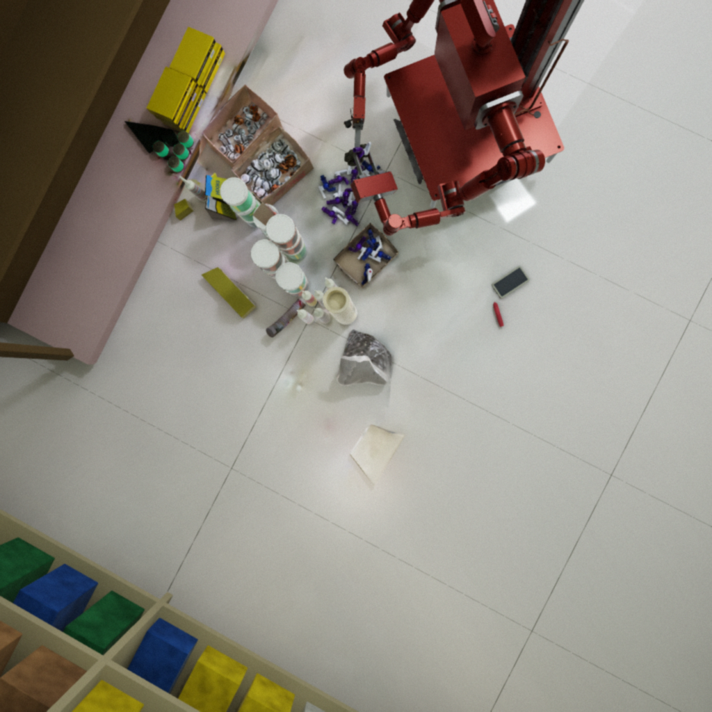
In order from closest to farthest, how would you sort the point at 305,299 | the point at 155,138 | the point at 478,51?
the point at 478,51
the point at 305,299
the point at 155,138

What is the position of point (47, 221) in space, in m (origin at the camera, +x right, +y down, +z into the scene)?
(-1.353, -0.590, 2.325)

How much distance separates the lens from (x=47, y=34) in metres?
1.765

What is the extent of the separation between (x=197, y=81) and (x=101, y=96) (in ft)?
1.374

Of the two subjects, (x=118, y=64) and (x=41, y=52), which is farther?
(x=118, y=64)

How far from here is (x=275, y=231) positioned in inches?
80.84

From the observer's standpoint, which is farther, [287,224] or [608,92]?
[608,92]

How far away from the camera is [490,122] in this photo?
174.9 cm

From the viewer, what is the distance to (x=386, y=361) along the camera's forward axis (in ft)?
7.681

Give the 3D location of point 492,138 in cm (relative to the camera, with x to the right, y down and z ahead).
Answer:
(55.1, -87.6, 213.5)

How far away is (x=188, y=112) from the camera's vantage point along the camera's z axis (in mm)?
2317

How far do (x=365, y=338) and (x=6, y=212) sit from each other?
4.568 feet

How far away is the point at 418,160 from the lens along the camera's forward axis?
2147 mm

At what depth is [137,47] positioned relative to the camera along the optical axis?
2.347m

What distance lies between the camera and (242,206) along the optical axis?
2.116 metres

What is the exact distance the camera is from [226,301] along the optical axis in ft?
7.829

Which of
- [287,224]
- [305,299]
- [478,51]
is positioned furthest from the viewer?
[305,299]

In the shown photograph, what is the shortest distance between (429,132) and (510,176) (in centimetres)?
58.4

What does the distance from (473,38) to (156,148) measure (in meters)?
1.405

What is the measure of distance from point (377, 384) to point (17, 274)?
5.362ft

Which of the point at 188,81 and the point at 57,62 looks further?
the point at 188,81

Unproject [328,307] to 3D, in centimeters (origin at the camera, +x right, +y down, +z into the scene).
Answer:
(-10.4, -18.3, 201.0)

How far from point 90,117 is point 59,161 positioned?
65.7cm
